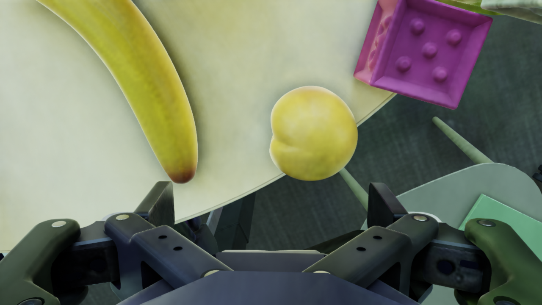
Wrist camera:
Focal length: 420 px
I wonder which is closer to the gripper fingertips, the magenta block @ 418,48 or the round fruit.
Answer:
The round fruit.
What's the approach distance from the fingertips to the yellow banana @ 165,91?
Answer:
7.9 centimeters.
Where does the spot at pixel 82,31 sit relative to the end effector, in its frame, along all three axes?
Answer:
11.4 centimeters to the left, 7.5 centimeters up, 7.7 centimeters forward.
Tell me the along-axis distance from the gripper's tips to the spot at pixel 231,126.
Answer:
11.3 centimeters.
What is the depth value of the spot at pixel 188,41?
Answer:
29.0 centimeters.
